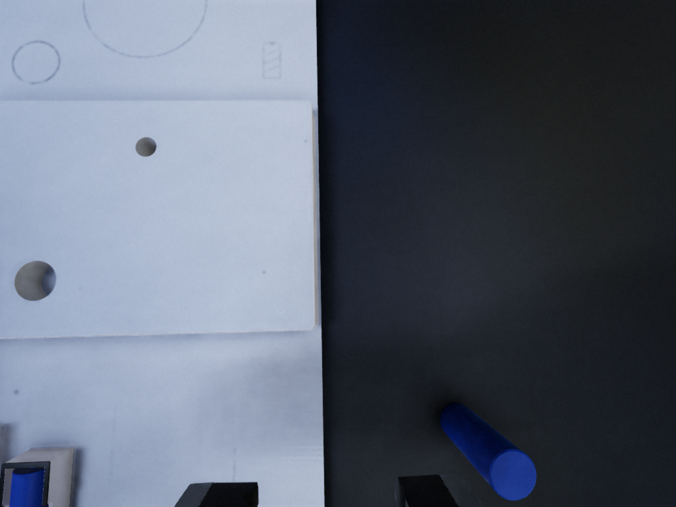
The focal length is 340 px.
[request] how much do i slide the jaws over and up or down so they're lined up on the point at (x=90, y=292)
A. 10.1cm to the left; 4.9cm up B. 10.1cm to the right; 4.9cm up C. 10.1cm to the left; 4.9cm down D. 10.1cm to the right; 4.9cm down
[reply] A
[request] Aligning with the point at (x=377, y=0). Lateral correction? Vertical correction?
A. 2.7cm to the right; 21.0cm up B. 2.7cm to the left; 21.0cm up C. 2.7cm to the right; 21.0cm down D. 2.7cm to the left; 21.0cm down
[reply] A
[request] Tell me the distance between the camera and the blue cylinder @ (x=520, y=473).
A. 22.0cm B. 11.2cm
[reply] B
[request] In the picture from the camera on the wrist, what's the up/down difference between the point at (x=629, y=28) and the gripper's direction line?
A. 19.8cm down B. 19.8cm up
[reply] B
